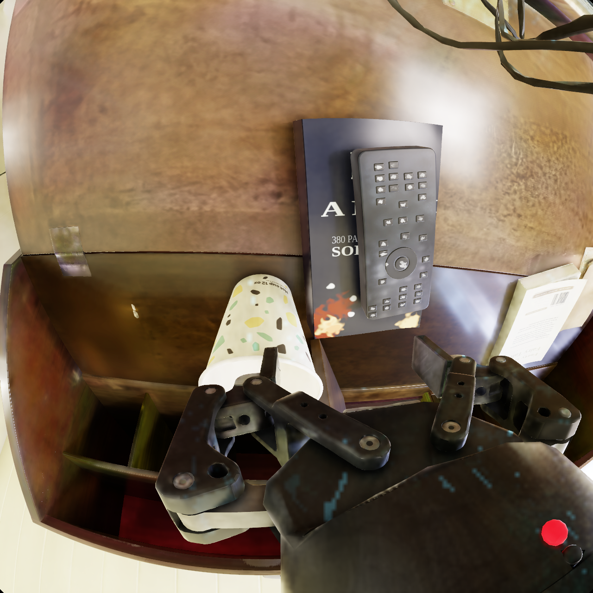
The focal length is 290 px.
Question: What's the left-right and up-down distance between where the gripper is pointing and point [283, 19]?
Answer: 3.8 centimetres left and 24.5 centimetres up

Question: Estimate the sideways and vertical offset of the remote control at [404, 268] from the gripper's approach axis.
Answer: 5.5 centimetres right and 4.4 centimetres up

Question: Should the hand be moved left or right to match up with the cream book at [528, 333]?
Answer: right

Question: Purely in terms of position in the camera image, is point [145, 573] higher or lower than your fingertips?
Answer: lower

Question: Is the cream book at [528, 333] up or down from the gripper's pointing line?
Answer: down

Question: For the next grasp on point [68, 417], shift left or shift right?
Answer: left

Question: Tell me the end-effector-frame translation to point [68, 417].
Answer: 36.3 centimetres left, 17.2 centimetres down and 10.9 centimetres forward

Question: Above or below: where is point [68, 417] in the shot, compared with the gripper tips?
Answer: below

